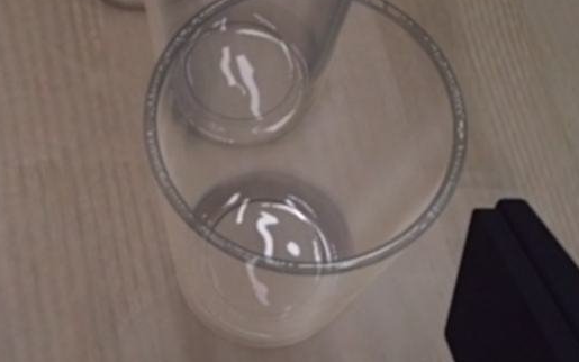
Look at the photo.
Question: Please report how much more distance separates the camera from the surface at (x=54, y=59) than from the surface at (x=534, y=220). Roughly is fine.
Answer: 17 cm.

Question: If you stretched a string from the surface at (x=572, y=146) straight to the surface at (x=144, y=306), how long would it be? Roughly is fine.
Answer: 16 cm.

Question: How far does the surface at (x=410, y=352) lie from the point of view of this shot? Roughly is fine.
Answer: 25 cm.

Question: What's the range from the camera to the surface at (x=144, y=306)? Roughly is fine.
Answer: 24 cm.

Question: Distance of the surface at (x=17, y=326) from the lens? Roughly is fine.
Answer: 24 cm.

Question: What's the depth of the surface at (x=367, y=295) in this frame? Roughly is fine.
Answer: 25 cm.

